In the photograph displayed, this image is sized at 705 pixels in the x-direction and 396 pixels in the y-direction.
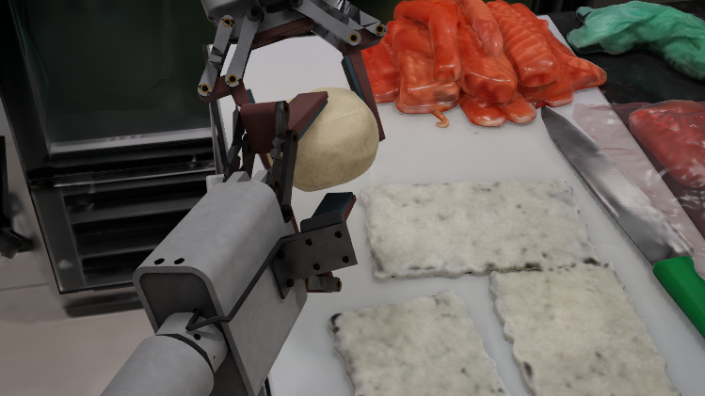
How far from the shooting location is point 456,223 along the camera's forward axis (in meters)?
0.760

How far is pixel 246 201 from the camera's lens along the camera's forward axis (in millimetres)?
444

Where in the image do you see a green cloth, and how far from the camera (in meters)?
(654, 30), 0.964 meters

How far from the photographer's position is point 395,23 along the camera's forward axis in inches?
37.83

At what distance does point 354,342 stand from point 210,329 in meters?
0.270

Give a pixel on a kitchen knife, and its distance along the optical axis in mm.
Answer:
(633, 213), 780 mm

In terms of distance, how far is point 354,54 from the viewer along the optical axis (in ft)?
1.886

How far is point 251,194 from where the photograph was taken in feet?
1.477

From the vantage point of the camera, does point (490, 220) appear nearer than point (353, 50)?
No

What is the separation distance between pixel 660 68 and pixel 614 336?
407mm

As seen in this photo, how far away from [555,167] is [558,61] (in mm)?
145

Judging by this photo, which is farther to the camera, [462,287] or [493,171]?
[493,171]

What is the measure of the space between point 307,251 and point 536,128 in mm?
469

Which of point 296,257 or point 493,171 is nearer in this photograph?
point 296,257

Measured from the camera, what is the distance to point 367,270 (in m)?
0.730

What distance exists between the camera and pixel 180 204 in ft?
5.670

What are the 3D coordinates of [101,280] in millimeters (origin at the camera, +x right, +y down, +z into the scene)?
(-526, 173, 1826)

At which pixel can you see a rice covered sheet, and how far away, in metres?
(455,237), 0.748 metres

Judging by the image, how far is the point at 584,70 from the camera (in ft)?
3.007

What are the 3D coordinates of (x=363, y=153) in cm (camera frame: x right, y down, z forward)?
(0.7, -2.8, 55.3)

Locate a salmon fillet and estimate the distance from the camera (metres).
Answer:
(478, 65), 0.875 metres
